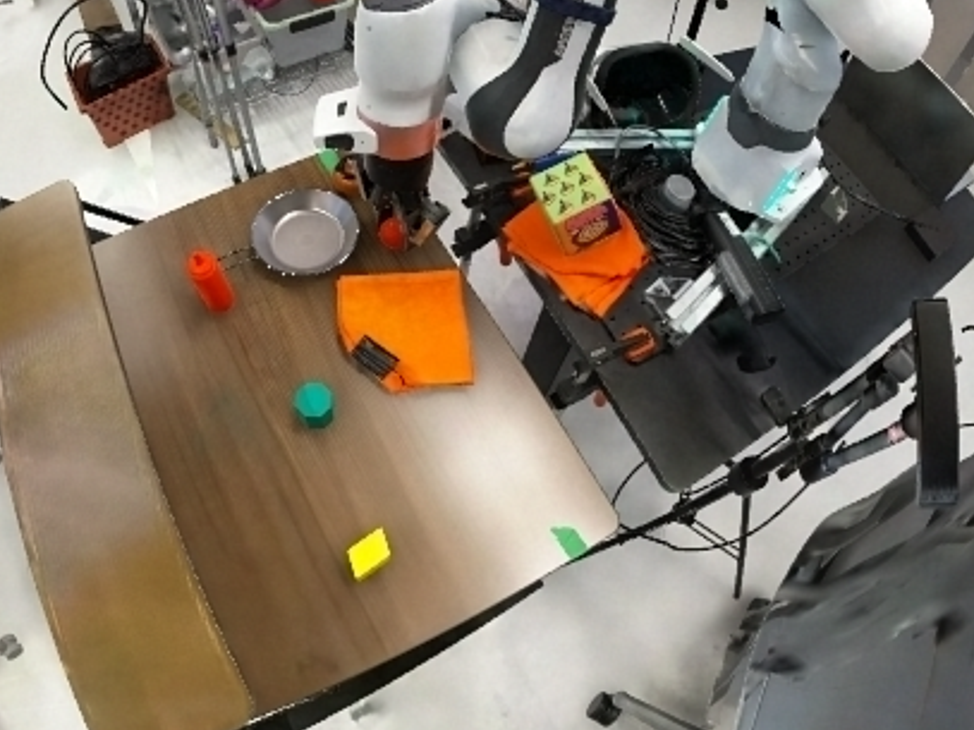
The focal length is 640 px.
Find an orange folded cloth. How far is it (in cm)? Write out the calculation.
Pixel: (412, 350)
Opposite edges: (342, 335), (466, 327)
Span in pixels = sqrt((466 - 342)^2 + (335 - 327)^2) = 124 px
Actual span: about 14.1 cm
Distance from the camera = focal length * actual span / span in pixels = 640 * 14.1 / 124 = 72.8 cm
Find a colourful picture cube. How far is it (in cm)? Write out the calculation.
Pixel: (565, 204)
Opposite edges: (543, 214), (605, 183)
Span in pixels = sqrt((605 - 543)^2 + (214 - 183)^2) = 69 px
Actual span: about 8.1 cm
Distance from the camera = focal length * actual span / span in pixels = 640 * 8.1 / 69 = 75.1 cm
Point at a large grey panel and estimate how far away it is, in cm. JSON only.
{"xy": [848, 692], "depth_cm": 46.4}
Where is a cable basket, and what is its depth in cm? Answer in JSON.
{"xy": [111, 80], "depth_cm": 164.8}
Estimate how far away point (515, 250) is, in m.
0.788
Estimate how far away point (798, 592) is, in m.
0.691
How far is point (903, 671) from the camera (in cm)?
38.4
